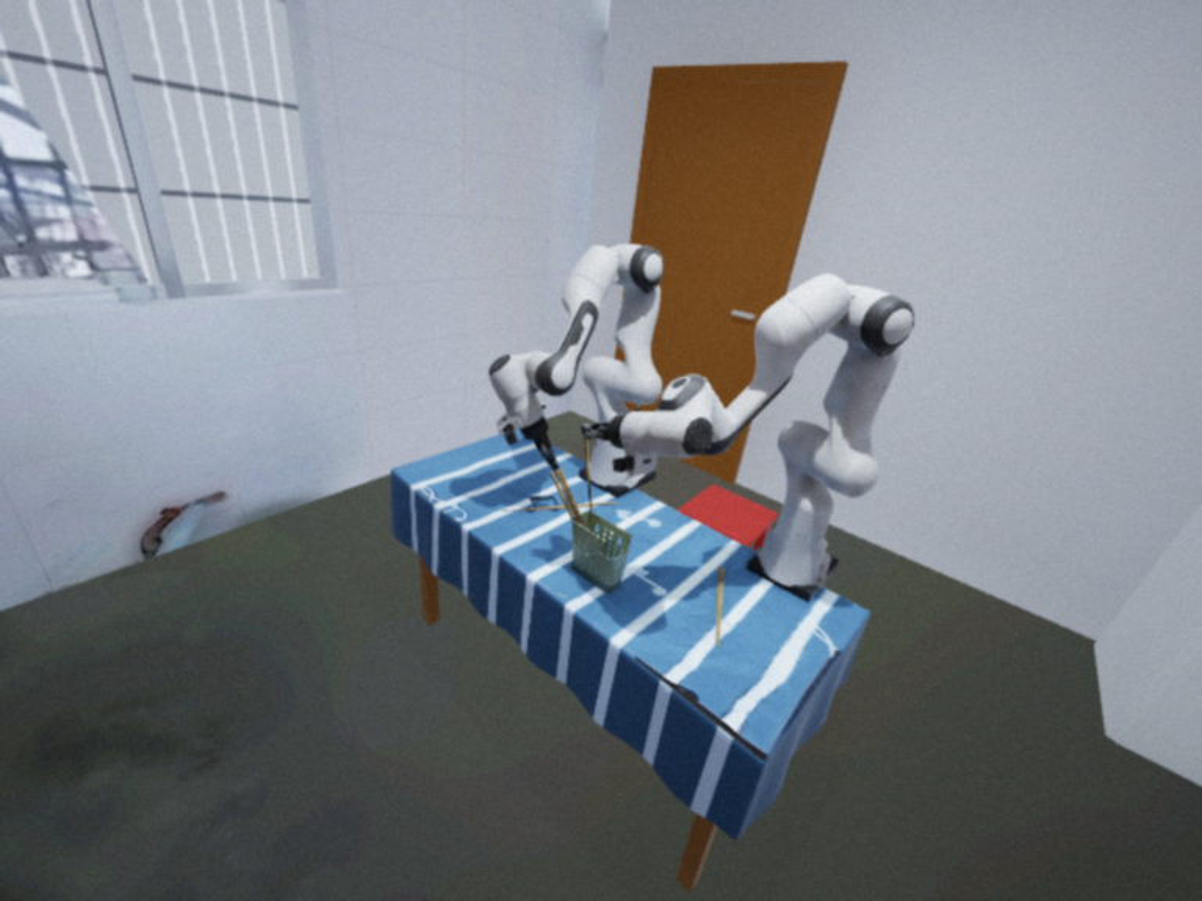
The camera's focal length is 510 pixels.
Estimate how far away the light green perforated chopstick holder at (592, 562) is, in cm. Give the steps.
Actual size ≈ 14.4 cm
Edge pixels: (573, 533), (625, 563)
Apparent size = √((625 − 573)² + (563 − 533)²) = 60 px
Distance = focal length × actual size ÷ apparent size = 510 × 14.4 ÷ 60 = 122.4 cm
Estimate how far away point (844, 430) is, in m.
1.110
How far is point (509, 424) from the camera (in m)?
1.341
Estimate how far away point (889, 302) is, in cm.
95.5
